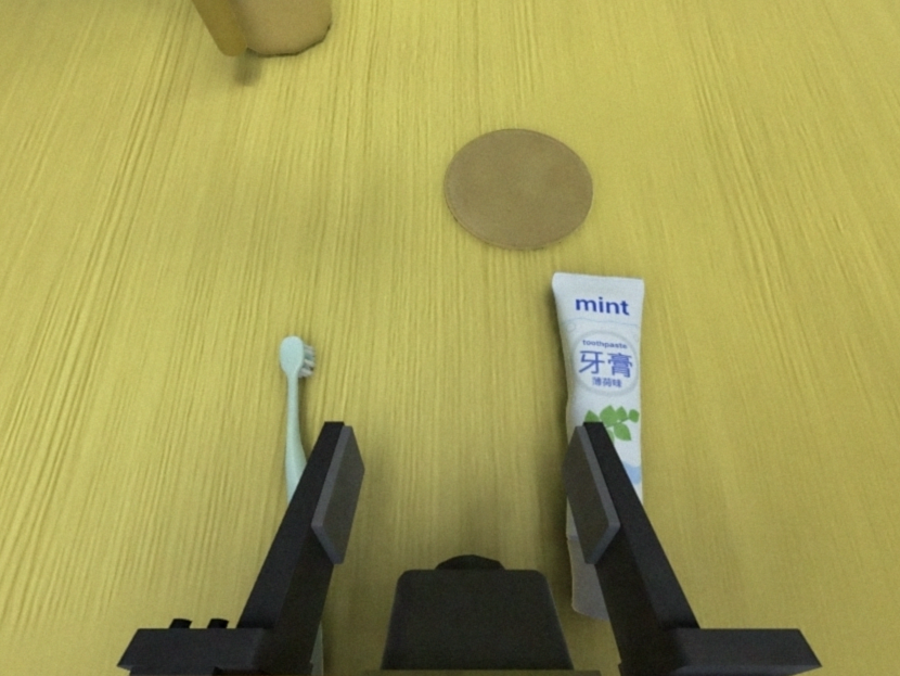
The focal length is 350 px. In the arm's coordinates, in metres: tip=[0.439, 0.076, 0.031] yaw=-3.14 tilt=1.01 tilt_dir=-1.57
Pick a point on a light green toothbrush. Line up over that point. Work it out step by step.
Light green toothbrush: pixel (293, 353)
Going straight down, the gripper lands at: (460, 459)
Error right in the image ~ -0.089 m
Error up in the image ~ 0.054 m
Image right, in the arm's axes = (cos(yaw), sin(yaw)) = (cos(-3.14), sin(-3.14)) = (-1.000, -0.002)
Image up, in the arm's axes = (-sin(yaw), cos(yaw)) = (0.002, -1.000)
Move = error right * image right + error up * image up = -0.089 * (-1.000, -0.002) + 0.054 * (0.002, -1.000) = (0.089, -0.054) m
New position = tip + move = (0.439, 0.076) + (0.089, -0.054) = (0.528, 0.022) m
Distance to move = sqrt(0.089**2 + (-0.054)**2) = 0.104 m
Lined up to begin with (within 0.02 m)? 0.104 >= 0.02, so no
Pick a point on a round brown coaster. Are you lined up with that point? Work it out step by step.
Round brown coaster: pixel (502, 191)
Going straight down, the gripper lands at: (460, 459)
Error right in the image ~ 0.027 m
Error up in the image ~ 0.174 m
Image right, in the arm's axes = (cos(yaw), sin(yaw)) = (cos(-3.14), sin(-3.14)) = (-1.000, -0.002)
Image up, in the arm's axes = (-sin(yaw), cos(yaw)) = (0.002, -1.000)
Move = error right * image right + error up * image up = 0.027 * (-1.000, -0.002) + 0.174 * (0.002, -1.000) = (-0.027, -0.174) m
New position = tip + move = (0.439, 0.076) + (-0.027, -0.174) = (0.412, -0.098) m
Distance to move = sqrt((-0.027)**2 + (-0.174)**2) = 0.176 m
Lined up (within 0.02 m)? 0.176 >= 0.02, so no
